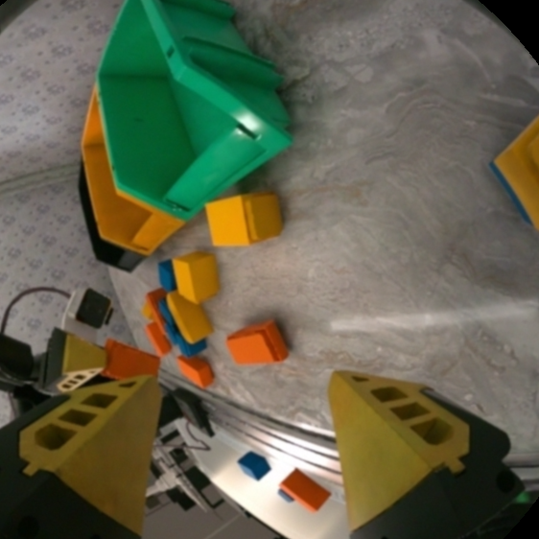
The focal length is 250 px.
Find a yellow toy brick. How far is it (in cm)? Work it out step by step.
Position in the image: (241, 221)
Edges: (240, 194), (250, 244)
Apparent size = √((250 − 240)² + (244 − 194)²) = 51 px
Real size ≈ 3.2 cm
Depth = focal length × real size / apparent size = 250 × 3.2 / 51 = 15.7 cm
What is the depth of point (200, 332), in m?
0.286
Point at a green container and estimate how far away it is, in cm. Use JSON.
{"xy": [228, 108], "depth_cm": 9.8}
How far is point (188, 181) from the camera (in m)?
0.160
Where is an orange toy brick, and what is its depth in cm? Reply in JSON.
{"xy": [116, 365], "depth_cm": 18.6}
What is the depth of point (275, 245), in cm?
18.2
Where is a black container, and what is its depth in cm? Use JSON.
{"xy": [106, 254], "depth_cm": 36.8}
